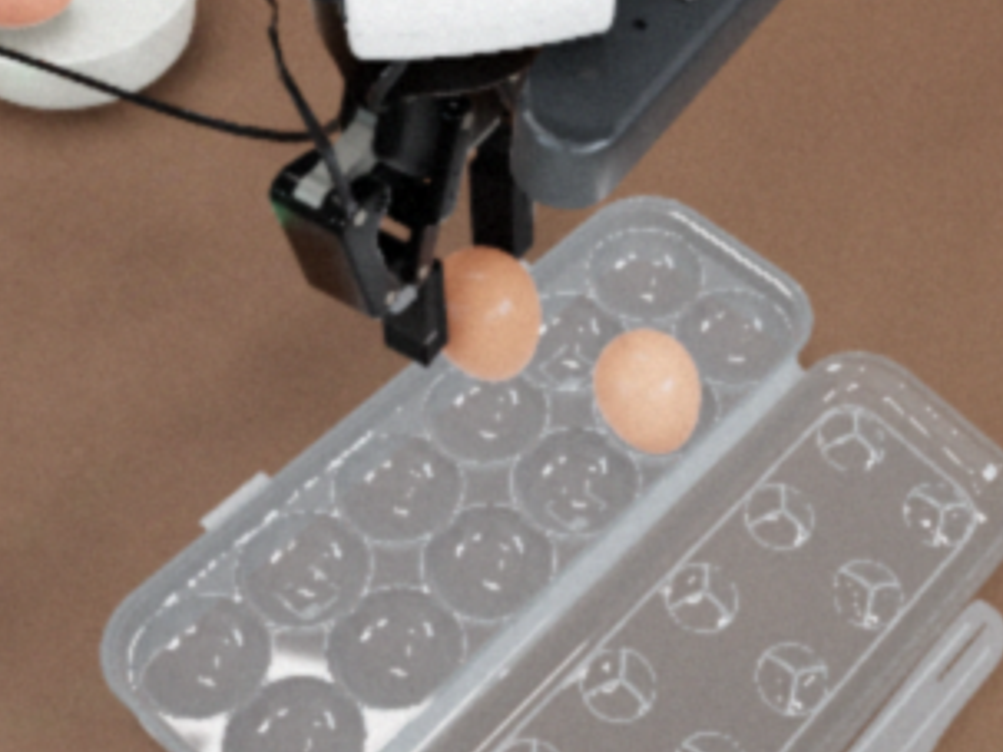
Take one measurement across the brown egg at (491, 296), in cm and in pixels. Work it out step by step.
Actual size ≈ 4.7 cm
Edge pixels: (488, 380), (493, 248)
Size in the image = √((493 - 488)² + (380 - 248)²) = 132 px
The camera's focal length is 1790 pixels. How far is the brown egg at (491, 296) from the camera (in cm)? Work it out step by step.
Distance = focal length × actual size / size in the image = 1790 × 4.7 / 132 = 63.7 cm
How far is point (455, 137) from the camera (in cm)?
54.0
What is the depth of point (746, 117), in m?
0.835
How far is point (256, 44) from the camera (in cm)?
84.0
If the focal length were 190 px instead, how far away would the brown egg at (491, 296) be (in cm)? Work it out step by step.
Distance = focal length × actual size / size in the image = 190 × 4.7 / 132 = 6.8 cm
